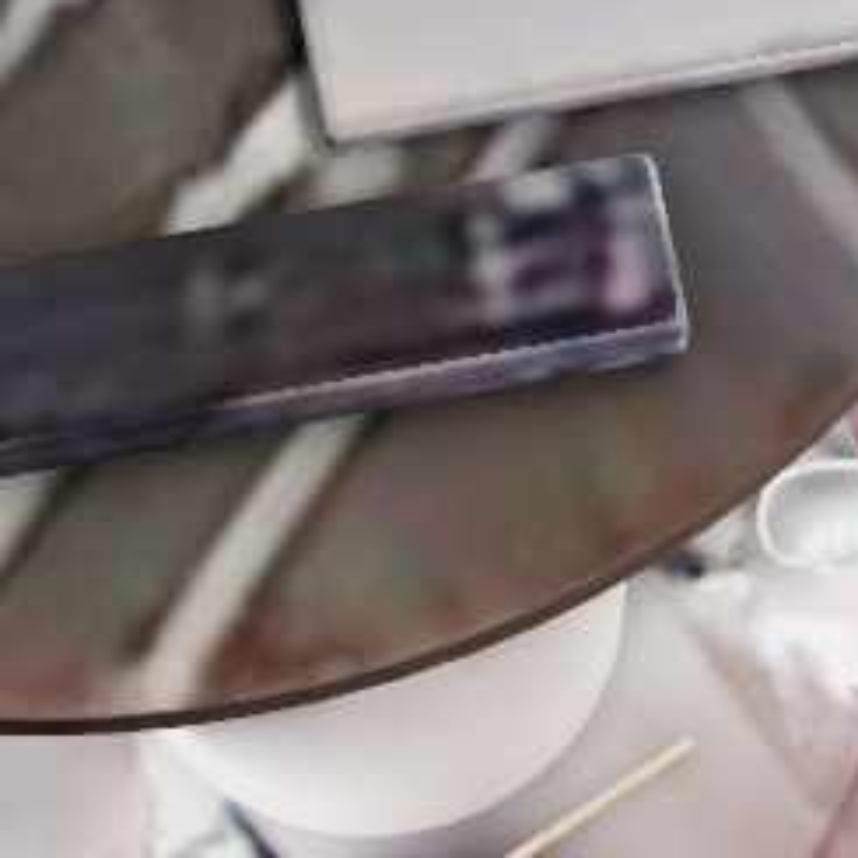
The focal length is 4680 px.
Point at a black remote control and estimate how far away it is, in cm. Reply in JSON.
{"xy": [439, 292], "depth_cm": 108.7}
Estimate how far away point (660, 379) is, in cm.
109.7
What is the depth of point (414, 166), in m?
1.121
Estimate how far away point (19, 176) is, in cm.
111.8
